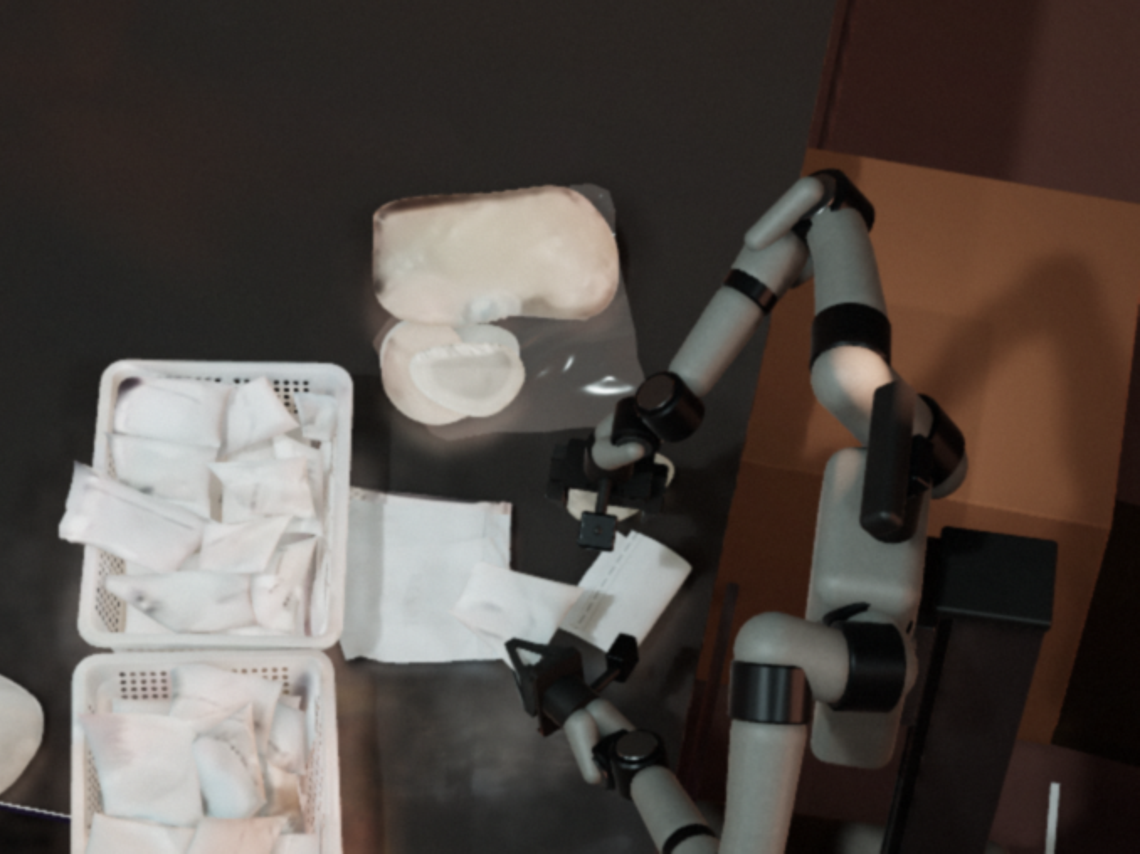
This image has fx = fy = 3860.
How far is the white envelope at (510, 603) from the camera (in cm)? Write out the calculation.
True size ~ 12.2 cm
Edges: (469, 575), (554, 633)
Apparent size = sqrt((554 - 469)**2 + (633 - 575)**2) = 103 px
Distance = focal length * true size / apparent size = 3860 * 12.2 / 103 = 457.2 cm
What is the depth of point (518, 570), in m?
4.71
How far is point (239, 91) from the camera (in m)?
5.11
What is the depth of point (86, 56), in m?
5.14
